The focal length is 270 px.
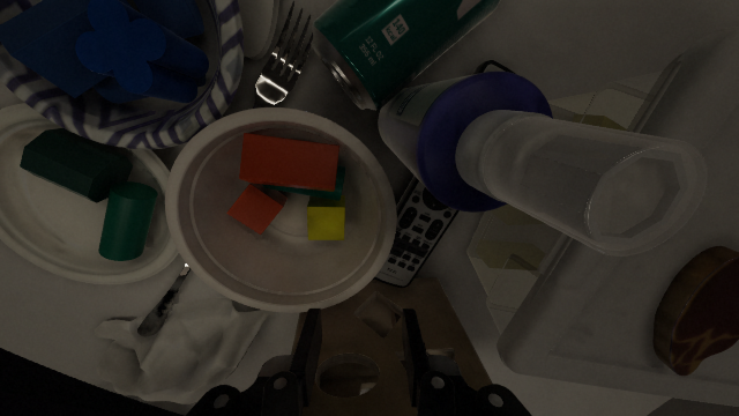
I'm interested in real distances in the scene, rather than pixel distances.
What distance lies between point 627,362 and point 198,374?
354mm

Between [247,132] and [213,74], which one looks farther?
[213,74]

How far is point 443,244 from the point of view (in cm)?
27.3

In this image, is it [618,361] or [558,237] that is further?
[618,361]

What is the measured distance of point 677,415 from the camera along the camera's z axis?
1070mm

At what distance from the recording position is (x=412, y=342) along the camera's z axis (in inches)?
4.59

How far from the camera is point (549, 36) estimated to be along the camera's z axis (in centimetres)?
20.9

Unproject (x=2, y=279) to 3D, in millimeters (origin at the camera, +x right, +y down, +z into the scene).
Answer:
(-338, 65, 246)

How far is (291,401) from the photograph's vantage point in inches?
3.54

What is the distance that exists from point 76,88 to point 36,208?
5.68 inches

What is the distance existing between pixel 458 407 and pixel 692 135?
149 millimetres

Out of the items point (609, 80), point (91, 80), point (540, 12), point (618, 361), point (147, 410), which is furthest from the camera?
point (147, 410)

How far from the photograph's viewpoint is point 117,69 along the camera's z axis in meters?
0.132

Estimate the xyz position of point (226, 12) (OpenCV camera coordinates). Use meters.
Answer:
(-0.083, -0.114, 0.155)

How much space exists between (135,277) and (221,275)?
10.5 cm

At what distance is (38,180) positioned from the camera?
0.704 ft

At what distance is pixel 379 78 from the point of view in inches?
6.04
